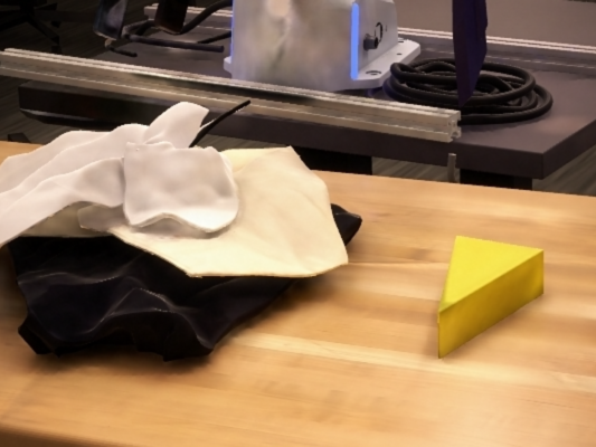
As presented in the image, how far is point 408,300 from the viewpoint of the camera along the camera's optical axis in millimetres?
1448

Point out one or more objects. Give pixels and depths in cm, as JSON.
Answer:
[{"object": "yellow sponge block", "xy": [471, 303], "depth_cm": 135.8}, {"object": "white cloth", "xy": [163, 162], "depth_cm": 149.0}]

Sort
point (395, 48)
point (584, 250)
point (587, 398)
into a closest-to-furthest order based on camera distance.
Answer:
point (587, 398), point (584, 250), point (395, 48)

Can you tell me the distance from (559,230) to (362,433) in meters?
0.426

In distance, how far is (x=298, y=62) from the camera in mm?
1926

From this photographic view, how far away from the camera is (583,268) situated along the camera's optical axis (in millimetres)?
1500

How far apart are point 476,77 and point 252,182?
13.00 inches

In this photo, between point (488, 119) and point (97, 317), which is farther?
point (488, 119)

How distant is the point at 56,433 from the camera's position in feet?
4.080

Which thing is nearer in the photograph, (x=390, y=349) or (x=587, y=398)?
(x=587, y=398)

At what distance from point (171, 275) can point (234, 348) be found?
0.086 meters

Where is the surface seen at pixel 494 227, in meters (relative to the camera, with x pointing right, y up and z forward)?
(0.164, -0.003, 1.605)

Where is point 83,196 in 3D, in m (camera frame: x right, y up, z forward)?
(-0.159, 0.020, 1.431)

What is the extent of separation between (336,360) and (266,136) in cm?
60.4

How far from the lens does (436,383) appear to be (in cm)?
129.4

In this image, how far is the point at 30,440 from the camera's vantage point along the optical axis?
1.250 meters

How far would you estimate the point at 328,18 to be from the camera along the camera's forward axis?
6.302 feet

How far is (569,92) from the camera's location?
6.368ft
